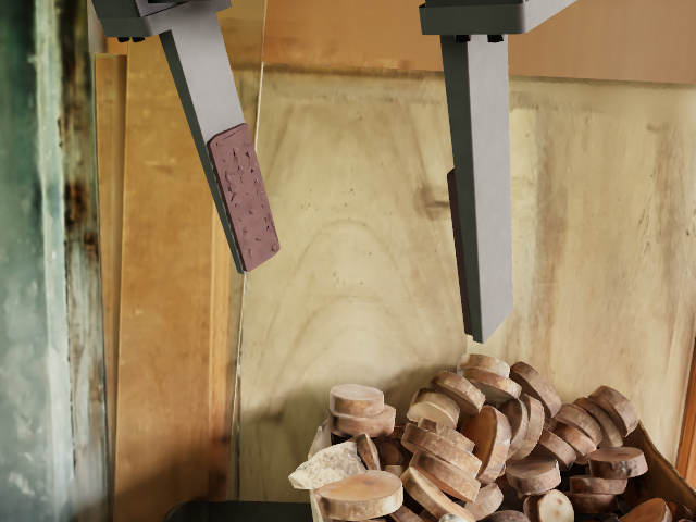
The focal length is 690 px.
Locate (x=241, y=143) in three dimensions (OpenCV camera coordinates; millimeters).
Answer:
(-39, -43, 253)

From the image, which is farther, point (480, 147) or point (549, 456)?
point (549, 456)

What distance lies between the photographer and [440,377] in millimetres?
774

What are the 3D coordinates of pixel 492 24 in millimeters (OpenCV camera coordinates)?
(30, -50, 146)

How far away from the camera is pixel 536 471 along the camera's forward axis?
0.737 m

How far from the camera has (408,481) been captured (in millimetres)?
666

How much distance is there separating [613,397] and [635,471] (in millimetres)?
79

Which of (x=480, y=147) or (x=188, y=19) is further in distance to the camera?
(x=188, y=19)

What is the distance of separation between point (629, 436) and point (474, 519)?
0.732 ft

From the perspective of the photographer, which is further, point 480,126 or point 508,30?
point 480,126

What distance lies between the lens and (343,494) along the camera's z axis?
0.633 metres

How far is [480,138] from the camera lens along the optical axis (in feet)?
0.580

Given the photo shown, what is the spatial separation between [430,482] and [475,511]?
2.08 inches

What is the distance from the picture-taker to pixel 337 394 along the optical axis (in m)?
0.770

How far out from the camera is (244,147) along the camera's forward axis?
255mm

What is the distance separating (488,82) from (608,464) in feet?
2.112

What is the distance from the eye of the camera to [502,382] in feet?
2.506

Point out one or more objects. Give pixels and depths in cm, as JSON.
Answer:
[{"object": "loose wooden disc", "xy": [445, 450], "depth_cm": 68.7}]
